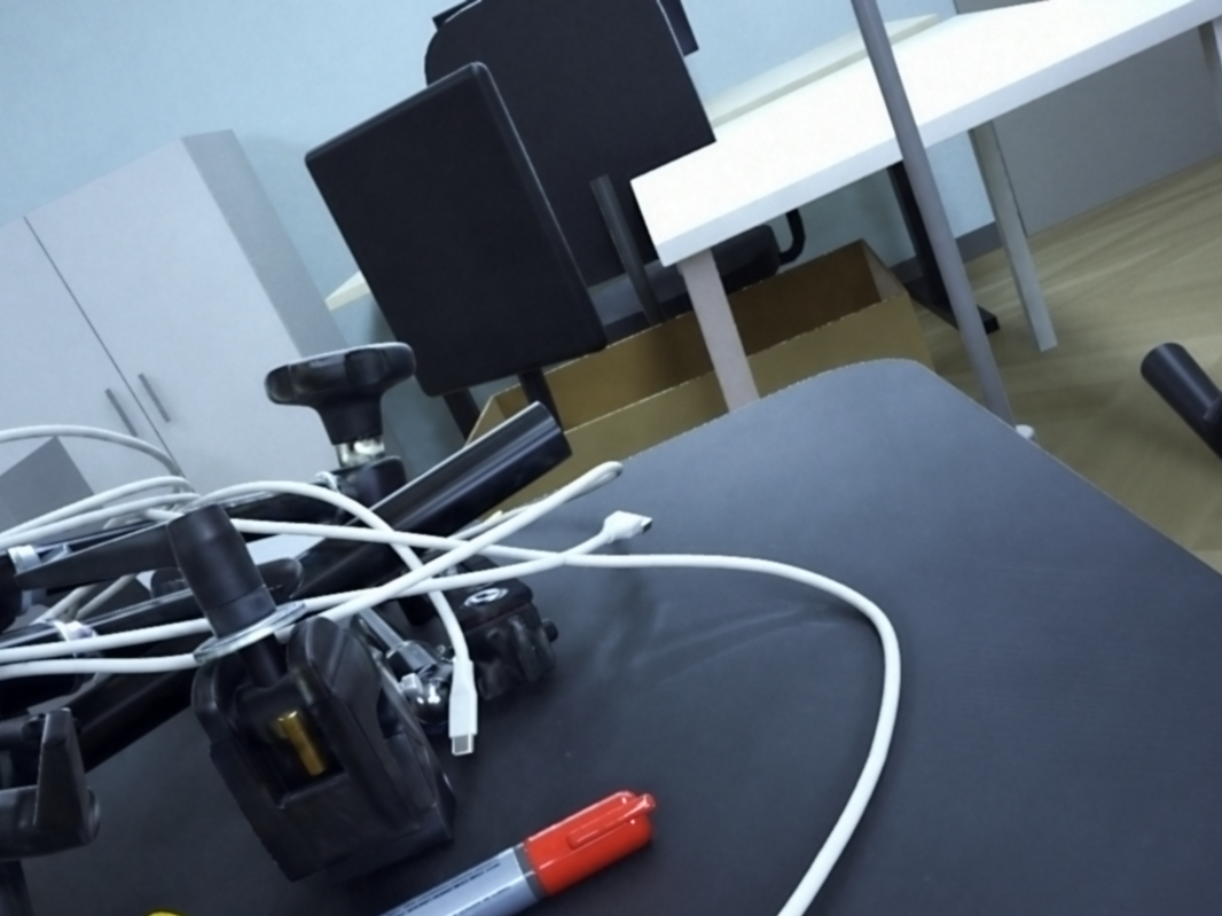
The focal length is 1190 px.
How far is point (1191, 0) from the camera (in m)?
1.329
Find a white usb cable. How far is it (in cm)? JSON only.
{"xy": [341, 612], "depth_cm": 38.9}
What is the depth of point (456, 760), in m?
0.458
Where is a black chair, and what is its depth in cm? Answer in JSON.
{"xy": [391, 197], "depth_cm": 177.8}
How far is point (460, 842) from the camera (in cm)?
40.4
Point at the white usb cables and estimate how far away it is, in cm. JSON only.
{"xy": [852, 817], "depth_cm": 31.7}
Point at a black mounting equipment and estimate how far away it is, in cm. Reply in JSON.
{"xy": [358, 699], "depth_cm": 35.8}
